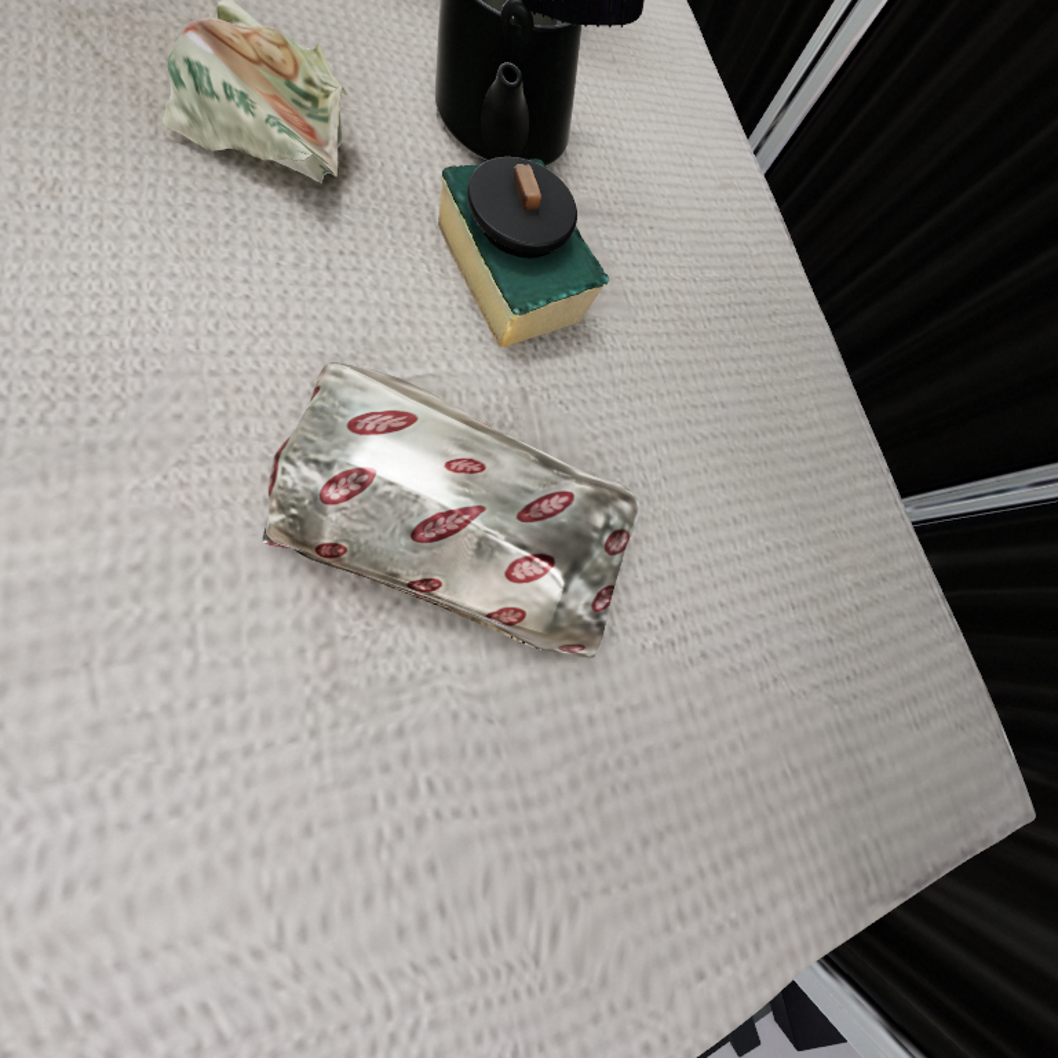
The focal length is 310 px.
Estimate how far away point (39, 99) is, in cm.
16.1
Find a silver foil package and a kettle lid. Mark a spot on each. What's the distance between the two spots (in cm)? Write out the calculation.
Silver foil package: pixel (346, 485), depth ≈ 11.4 cm
Kettle lid: pixel (528, 192), depth ≈ 15.8 cm
Difference in the image plane ≈ 16.8 cm
Depth difference = 15.8 − 11.4 = 4.4 cm
Distance = √(difference in the image plane² + depth difference²) = √(16.8² + 4.4²) = 17.4 cm
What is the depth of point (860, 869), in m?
0.16
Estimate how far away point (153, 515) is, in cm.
13.4
